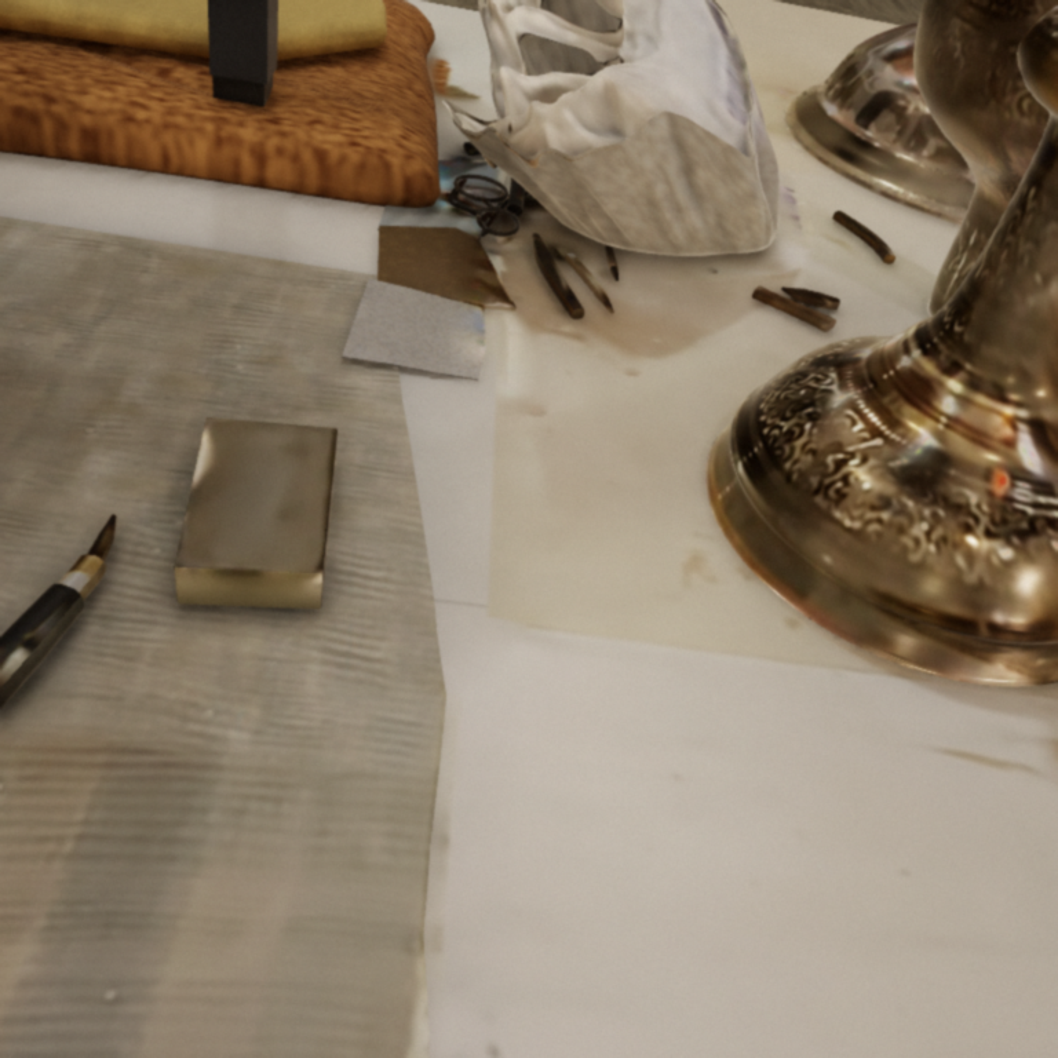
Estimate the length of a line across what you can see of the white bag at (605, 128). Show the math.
Real span ≈ 22.4 cm
Endpoints: (457, 128), (765, 128)
Span in the image = 765 - 457 = 308 px
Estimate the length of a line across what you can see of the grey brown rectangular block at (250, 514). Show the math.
Real span ≈ 6.4 cm
Endpoints: (186, 508), (328, 522)
Span in the image = √((328 - 186)² + (522 - 508)²) = 143 px
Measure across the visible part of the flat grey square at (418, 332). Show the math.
Real span ≈ 8.5 cm
Endpoints: (355, 318), (486, 348)
Span in the image = √((486 - 355)² + (348 - 318)²) = 134 px
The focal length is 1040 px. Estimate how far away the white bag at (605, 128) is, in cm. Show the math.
Depth = focal length × real span / span in the image = 1040 × 22.4 / 308 = 75.6 cm
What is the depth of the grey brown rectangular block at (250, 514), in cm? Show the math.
Depth = focal length × real span / span in the image = 1040 × 6.4 / 143 = 46.5 cm
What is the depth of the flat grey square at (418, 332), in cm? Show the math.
Depth = focal length × real span / span in the image = 1040 × 8.5 / 134 = 66.0 cm
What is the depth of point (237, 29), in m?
0.750
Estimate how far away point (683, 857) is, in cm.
41.3
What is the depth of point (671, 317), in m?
0.752
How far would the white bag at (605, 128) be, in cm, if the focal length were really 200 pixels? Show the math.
Depth = focal length × real span / span in the image = 200 × 22.4 / 308 = 14.5 cm
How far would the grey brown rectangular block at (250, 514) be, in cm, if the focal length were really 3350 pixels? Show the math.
Depth = focal length × real span / span in the image = 3350 × 6.4 / 143 = 149.9 cm
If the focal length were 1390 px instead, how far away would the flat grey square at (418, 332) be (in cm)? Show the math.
Depth = focal length × real span / span in the image = 1390 × 8.5 / 134 = 88.2 cm
